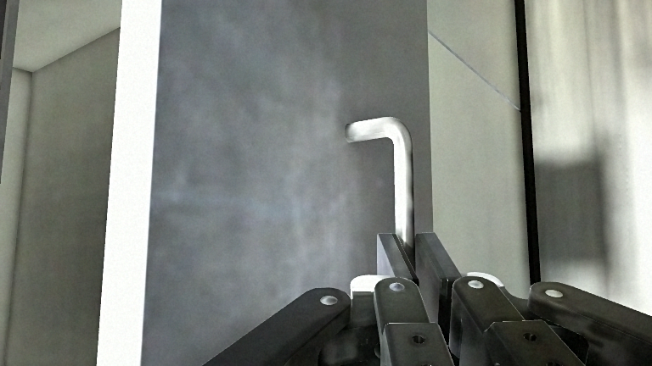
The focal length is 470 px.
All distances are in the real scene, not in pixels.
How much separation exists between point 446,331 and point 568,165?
2.402ft

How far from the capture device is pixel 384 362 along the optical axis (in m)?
0.102

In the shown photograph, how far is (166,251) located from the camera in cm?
11.8

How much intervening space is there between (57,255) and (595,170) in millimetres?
748

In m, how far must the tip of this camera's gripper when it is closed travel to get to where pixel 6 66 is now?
0.183

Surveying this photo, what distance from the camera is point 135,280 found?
0.114m

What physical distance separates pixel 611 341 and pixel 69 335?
43.5 cm

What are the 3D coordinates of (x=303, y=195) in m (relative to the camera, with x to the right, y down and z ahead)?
(-0.008, 0.004, 0.163)

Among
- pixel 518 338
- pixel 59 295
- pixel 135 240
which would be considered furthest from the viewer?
pixel 59 295

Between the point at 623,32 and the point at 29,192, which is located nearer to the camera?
the point at 29,192

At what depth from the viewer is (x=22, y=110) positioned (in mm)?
523

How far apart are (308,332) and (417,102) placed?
0.165 metres

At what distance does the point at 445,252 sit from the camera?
0.490 ft

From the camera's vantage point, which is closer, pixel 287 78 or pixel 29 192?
pixel 287 78

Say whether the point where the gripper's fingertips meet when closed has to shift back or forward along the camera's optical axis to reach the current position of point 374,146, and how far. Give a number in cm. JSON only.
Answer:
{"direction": "forward", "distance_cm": 3.3}

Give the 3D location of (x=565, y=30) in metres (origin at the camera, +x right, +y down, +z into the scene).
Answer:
(0.405, -0.259, 0.799)

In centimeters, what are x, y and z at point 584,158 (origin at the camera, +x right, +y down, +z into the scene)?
(41.5, -4.0, 75.8)

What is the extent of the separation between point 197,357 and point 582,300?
0.322ft

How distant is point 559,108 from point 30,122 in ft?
2.514

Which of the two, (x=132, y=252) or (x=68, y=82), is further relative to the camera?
(x=68, y=82)

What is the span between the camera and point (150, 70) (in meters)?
0.121

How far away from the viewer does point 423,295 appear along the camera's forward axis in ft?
0.512

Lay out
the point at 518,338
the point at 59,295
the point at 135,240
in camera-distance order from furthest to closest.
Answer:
the point at 59,295 > the point at 135,240 > the point at 518,338

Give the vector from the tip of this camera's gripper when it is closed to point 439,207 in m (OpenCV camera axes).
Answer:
(0.092, -0.001, 0.329)

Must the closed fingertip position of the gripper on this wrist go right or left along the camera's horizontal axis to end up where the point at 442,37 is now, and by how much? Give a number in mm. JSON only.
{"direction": "right", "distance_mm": 107}

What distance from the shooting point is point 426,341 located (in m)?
0.094

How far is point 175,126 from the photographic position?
123 millimetres
